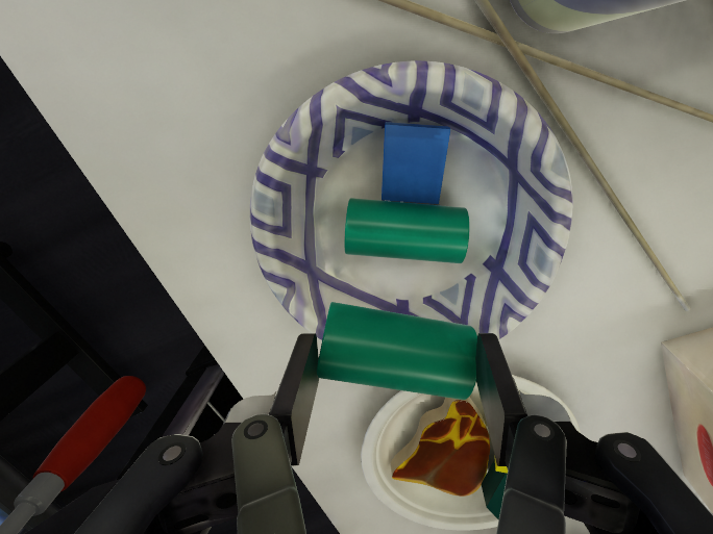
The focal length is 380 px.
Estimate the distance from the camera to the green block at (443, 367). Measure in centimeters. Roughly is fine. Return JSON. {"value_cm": 14}
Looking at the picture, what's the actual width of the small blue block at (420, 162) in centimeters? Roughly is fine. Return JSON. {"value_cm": 3}
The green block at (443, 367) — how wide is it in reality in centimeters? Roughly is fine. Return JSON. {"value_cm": 3}
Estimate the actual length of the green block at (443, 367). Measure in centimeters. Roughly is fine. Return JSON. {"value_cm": 6}
